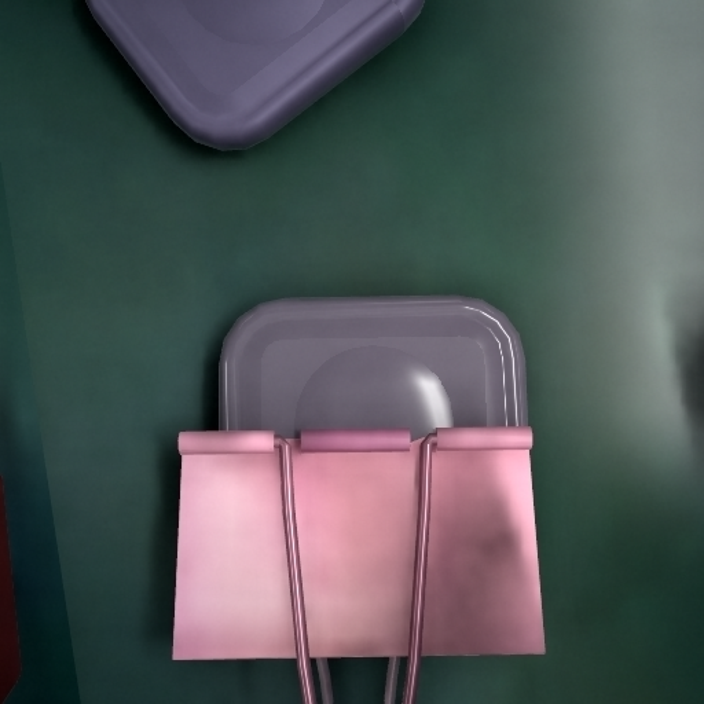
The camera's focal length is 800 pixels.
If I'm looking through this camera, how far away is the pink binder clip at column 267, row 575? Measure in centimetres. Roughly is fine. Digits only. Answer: 11
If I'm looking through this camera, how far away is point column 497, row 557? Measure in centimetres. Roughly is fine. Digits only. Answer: 11
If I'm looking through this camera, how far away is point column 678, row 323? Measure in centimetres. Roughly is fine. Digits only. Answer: 13
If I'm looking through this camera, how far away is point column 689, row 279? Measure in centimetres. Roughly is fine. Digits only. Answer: 13
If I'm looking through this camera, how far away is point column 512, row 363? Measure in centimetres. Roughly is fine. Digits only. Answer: 12
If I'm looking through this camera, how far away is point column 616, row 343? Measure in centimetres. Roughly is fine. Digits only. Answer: 13
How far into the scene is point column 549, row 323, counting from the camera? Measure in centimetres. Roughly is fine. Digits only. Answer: 13
